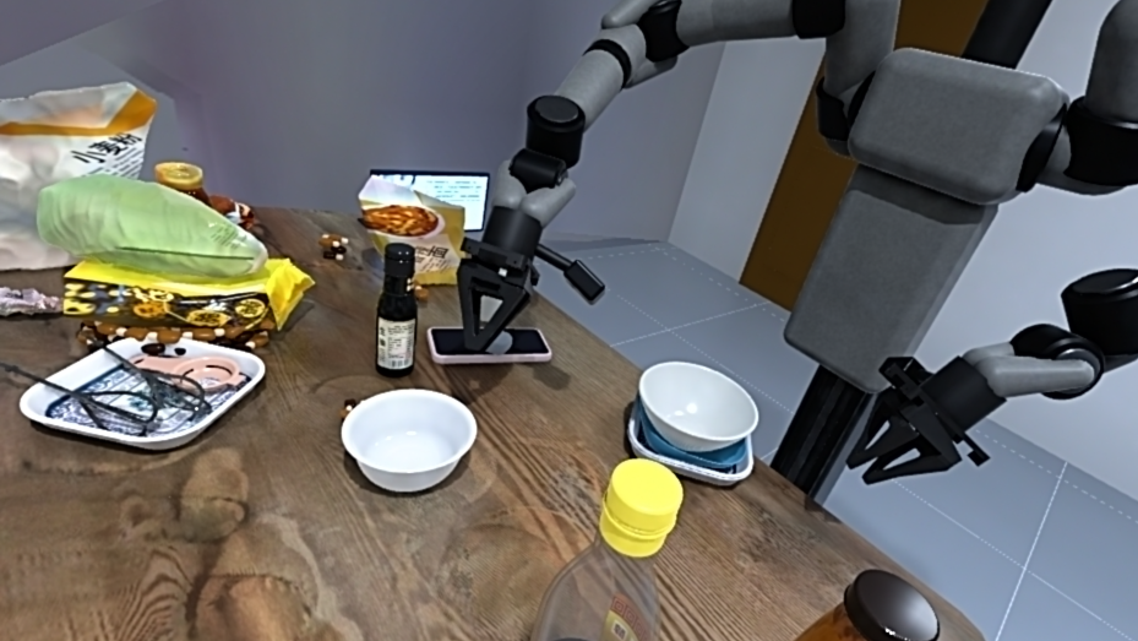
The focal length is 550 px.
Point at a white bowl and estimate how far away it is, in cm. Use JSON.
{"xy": [385, 430], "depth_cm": 55.3}
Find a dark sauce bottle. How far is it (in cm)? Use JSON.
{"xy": [390, 346], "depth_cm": 62.7}
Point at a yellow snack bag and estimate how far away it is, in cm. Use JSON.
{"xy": [164, 298], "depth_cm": 57.9}
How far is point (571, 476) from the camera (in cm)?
58.7
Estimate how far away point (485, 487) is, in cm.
54.5
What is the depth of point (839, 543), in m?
0.599
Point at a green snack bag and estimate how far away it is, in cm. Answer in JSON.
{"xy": [105, 229], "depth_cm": 55.4}
